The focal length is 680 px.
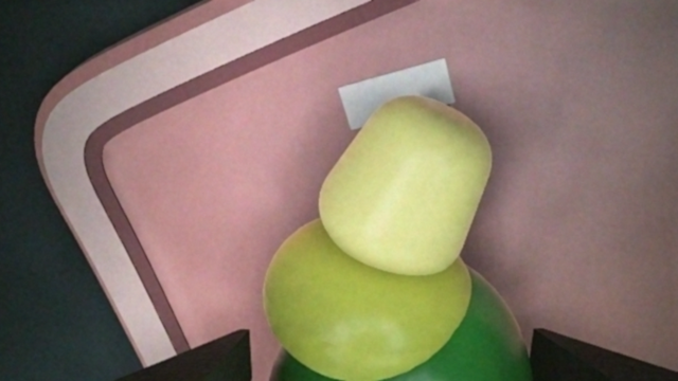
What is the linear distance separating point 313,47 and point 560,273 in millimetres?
60

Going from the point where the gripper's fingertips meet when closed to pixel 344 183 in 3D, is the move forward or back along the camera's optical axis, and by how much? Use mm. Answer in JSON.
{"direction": "back", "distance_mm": 24}

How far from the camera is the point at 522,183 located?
4.45 inches

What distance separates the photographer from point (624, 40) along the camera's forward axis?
0.102m

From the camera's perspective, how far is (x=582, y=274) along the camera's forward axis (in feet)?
0.398

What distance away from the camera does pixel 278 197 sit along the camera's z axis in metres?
0.115

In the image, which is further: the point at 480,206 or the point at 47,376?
the point at 47,376

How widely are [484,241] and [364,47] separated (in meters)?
0.041

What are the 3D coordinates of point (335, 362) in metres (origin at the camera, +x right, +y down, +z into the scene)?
(0.000, 0.022, 0.088)

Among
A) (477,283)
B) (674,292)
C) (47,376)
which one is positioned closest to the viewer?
(477,283)

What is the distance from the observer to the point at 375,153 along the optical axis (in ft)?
0.283

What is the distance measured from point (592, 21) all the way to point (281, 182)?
5.4cm

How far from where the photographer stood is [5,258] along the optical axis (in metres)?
0.132

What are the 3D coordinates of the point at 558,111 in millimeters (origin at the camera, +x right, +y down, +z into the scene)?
(35, -12, 107)

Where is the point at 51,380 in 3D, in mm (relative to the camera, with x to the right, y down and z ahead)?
(-62, 41, 147)

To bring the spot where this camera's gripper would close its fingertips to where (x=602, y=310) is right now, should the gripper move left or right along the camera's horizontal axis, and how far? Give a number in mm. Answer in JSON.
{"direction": "right", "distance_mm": 40}

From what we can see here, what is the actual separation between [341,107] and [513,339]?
43 millimetres

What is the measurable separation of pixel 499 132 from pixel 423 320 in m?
0.037

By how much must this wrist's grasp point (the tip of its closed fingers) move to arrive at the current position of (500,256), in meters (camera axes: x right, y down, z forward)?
(0.020, -0.014, 0.007)

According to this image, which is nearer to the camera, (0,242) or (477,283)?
(477,283)

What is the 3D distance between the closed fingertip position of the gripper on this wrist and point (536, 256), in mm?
30

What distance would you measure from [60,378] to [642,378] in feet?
0.383

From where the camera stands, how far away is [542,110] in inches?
4.21

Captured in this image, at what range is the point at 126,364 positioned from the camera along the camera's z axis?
0.475 ft

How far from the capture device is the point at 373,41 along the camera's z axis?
0.335 ft

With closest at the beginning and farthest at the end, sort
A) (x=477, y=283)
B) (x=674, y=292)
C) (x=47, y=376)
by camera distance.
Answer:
(x=477, y=283) → (x=674, y=292) → (x=47, y=376)

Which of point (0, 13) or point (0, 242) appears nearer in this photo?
point (0, 13)
